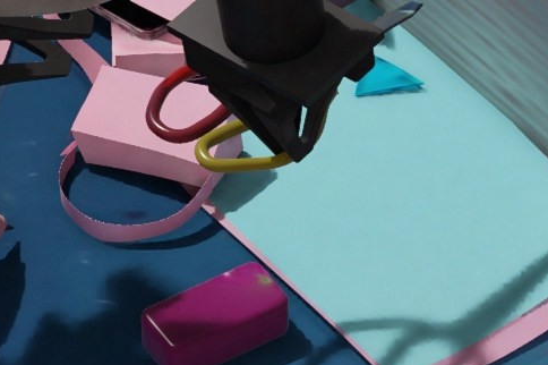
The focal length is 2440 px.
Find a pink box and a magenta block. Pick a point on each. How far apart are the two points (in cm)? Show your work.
Pink box: pixel (123, 139), depth ≈ 160.4 cm
Magenta block: pixel (207, 342), depth ≈ 148.0 cm
Difference in the image plane ≈ 14.8 cm
Depth difference = 160.4 − 148.0 = 12.4 cm
Distance = √(difference in the image plane² + depth difference²) = √(14.8² + 12.4²) = 19.3 cm
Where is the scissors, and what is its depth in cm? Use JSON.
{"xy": [210, 136], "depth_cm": 140.9}
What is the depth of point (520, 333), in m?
1.525
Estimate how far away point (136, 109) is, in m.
1.614
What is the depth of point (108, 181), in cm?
162.3
